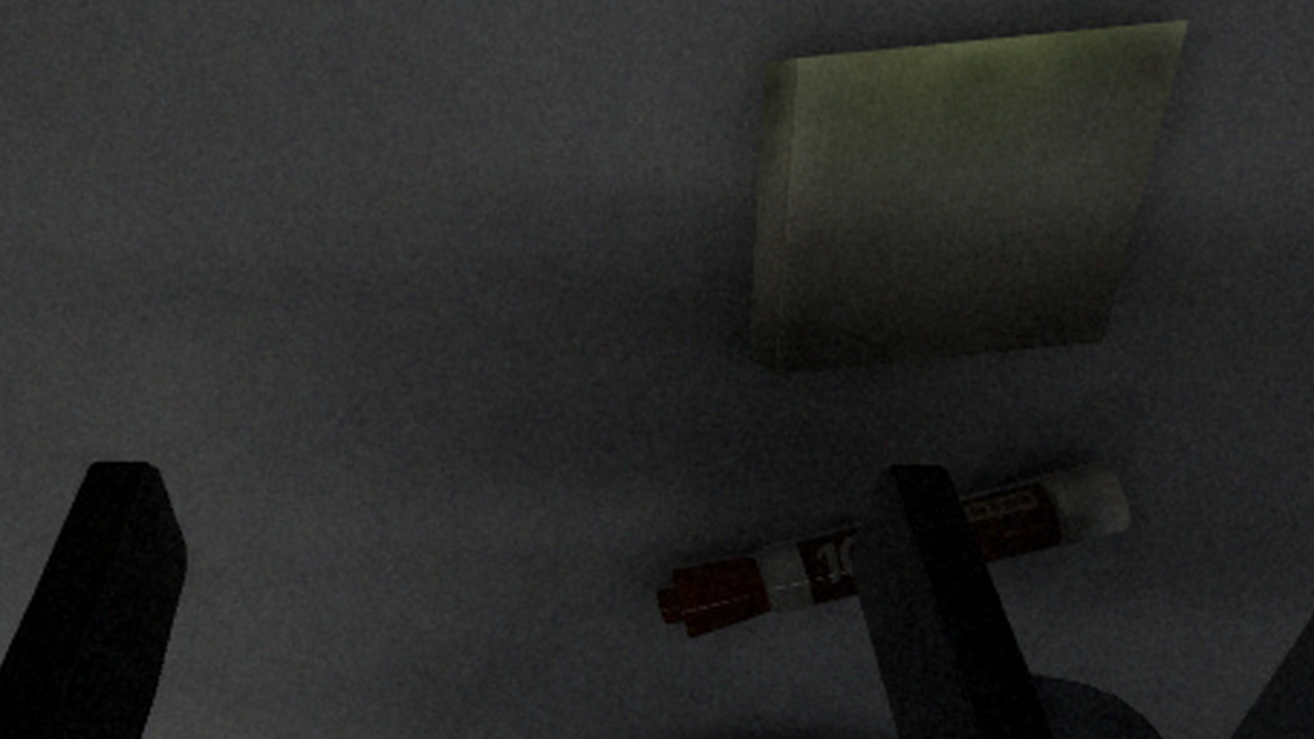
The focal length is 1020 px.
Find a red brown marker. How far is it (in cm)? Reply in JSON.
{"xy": [1029, 523], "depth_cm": 25.9}
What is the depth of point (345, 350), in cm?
24.0
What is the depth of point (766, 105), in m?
0.212
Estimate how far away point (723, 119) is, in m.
0.215
